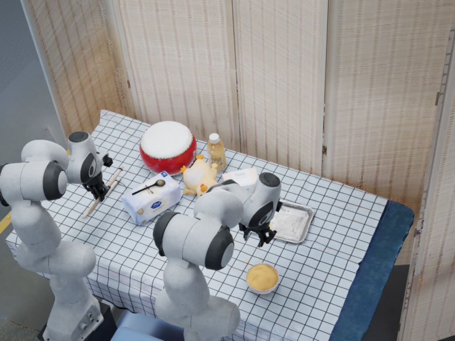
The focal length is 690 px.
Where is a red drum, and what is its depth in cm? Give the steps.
Location: (157, 154)
Endpoints: (139, 148), (196, 148)
Apparent span = 196 - 139 = 57 px
Real span ≈ 23.6 cm
Depth = focal length * real span / apparent span = 690 * 23.6 / 57 = 285.7 cm
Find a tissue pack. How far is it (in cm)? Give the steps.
Location: (147, 202)
Endpoints: (127, 212), (176, 182)
Apparent span = sqrt((176 - 127)^2 + (212 - 182)^2) = 57 px
Real span ≈ 22.2 cm
Depth = focal length * real span / apparent span = 690 * 22.2 / 57 = 268.7 cm
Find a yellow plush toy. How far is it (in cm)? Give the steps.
Location: (193, 176)
Endpoints: (185, 185), (216, 163)
Apparent span = sqrt((216 - 185)^2 + (185 - 163)^2) = 38 px
Real span ≈ 14.9 cm
Depth = focal length * real span / apparent span = 690 * 14.9 / 38 = 270.6 cm
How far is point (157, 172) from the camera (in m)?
2.84
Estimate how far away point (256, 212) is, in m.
2.10
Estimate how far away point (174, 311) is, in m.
1.93
